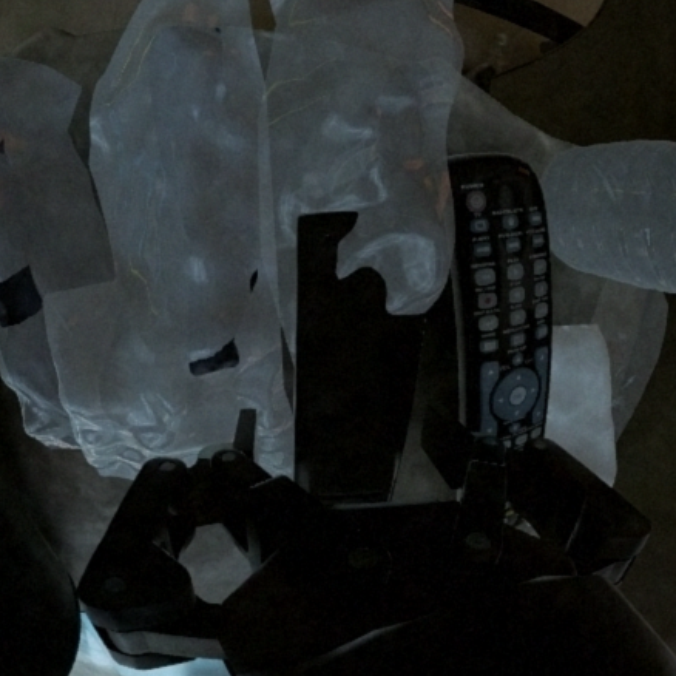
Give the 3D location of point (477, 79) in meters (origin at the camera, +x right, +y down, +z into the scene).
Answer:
(0.313, -0.540, 0.662)

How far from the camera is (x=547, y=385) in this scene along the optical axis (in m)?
0.17

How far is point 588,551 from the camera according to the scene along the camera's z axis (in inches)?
2.98

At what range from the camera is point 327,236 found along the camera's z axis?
0.13 metres

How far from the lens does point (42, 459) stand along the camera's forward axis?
16.2 centimetres

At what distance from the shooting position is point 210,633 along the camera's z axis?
57 millimetres

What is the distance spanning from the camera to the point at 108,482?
0.17 meters

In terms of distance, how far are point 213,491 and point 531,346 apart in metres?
0.14

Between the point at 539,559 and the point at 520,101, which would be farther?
the point at 520,101

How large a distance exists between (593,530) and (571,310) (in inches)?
5.63

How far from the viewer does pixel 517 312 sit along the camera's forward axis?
0.15 meters

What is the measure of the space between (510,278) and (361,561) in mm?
121

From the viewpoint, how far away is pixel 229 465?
10.5 centimetres

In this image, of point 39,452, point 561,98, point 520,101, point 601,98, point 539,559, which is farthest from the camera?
point 520,101

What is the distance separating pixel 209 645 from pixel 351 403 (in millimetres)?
105

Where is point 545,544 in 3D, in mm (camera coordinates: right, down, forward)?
(53, 50, 77)

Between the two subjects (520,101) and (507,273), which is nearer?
(507,273)
